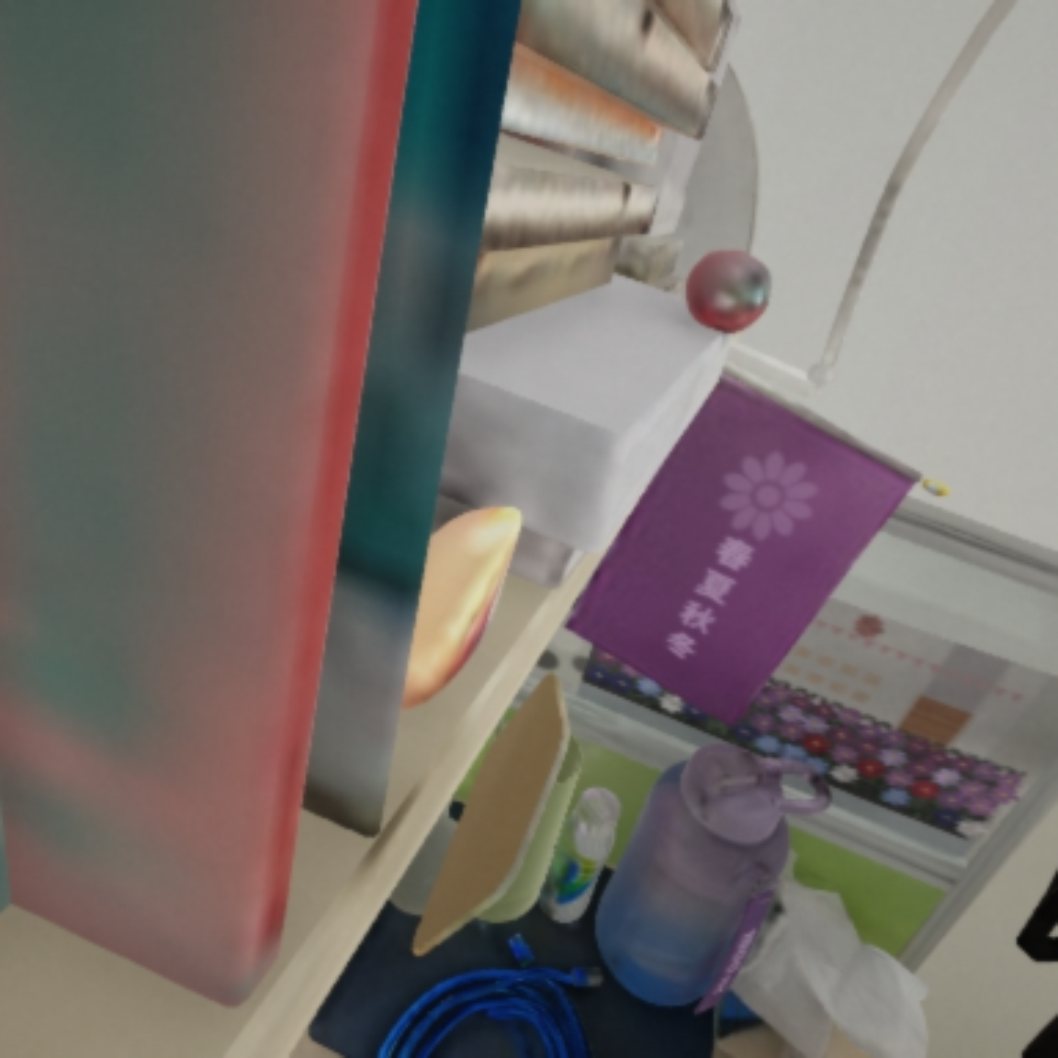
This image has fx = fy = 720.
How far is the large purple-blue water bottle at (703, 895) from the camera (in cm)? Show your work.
Actual size ~ 12.5 cm
Endpoints: (619, 857), (762, 922)
Apparent size = sqrt((762 - 619)**2 + (922 - 857)**2) = 157 px
Depth = focal length * actual size / apparent size = 720 * 12.5 / 157 = 57.3 cm
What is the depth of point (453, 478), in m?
0.155
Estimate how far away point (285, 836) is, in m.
0.072
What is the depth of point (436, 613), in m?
0.125
